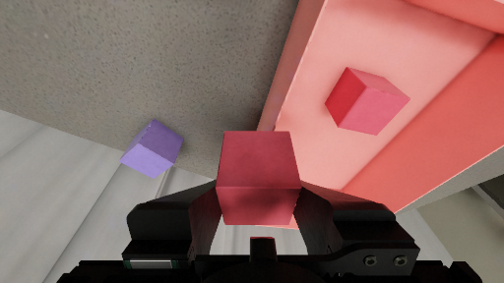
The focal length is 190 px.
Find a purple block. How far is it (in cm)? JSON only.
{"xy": [164, 145], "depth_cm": 27.7}
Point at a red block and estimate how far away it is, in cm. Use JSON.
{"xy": [252, 191], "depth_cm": 11.8}
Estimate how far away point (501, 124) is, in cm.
19.8
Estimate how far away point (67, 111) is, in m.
0.278
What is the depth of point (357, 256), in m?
0.074
